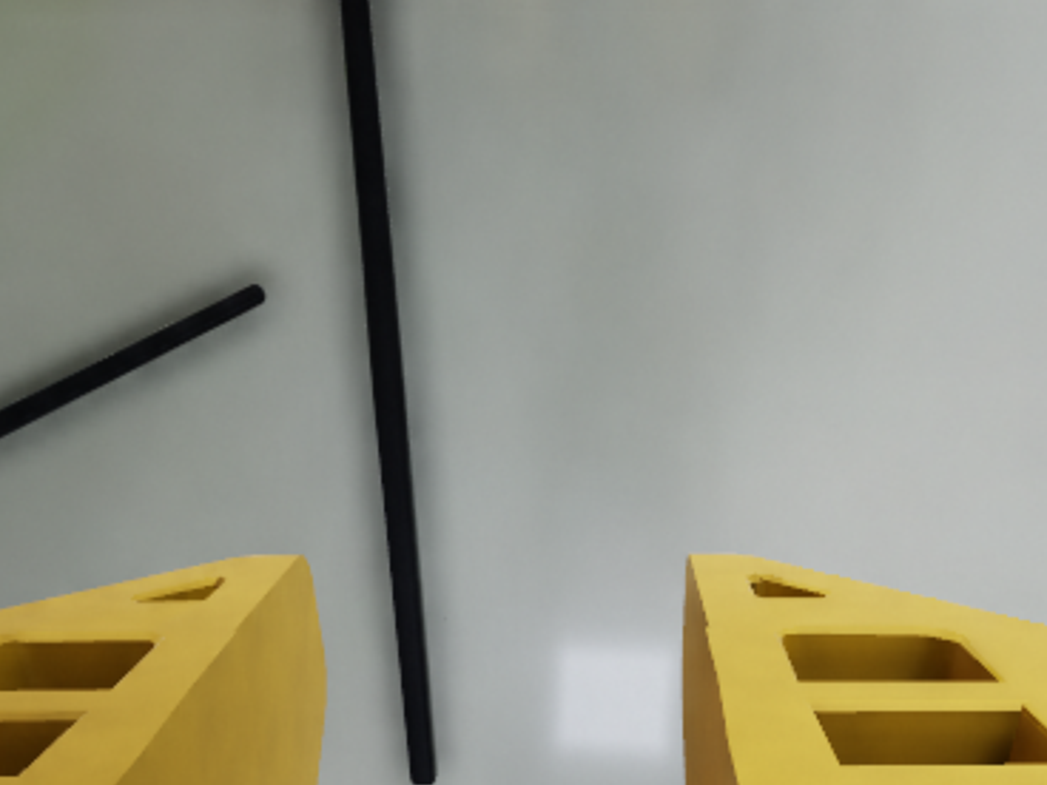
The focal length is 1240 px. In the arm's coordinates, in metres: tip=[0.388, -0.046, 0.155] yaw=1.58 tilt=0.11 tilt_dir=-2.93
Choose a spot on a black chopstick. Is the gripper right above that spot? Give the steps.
Black chopstick: pixel (169, 337)
Spot straight below the gripper: (569, 145)
Error right in the picture ≈ -0.082 m
Error up in the picture ≈ -0.038 m
Picture right, in the arm's axes = (cos(yaw), sin(yaw)) = (cos(1.58), sin(1.58)) = (-0.009, 1.000)
Picture up, in the arm's axes = (-sin(yaw), cos(yaw)) = (-1.000, -0.009)
Move = error right × picture right + error up × picture up = -0.082 × (-0.009, 1.000) + (-0.038) × (-1.000, -0.009) = (0.039, -0.082) m
New position = tip + move = (0.388, -0.046) + (0.039, -0.082) = (0.427, -0.128) m
Length of the move = √(0.039² + (-0.082)²) = 0.091 m
Lined up (within 0.02 m)? 0.091 ≥ 0.02, so no
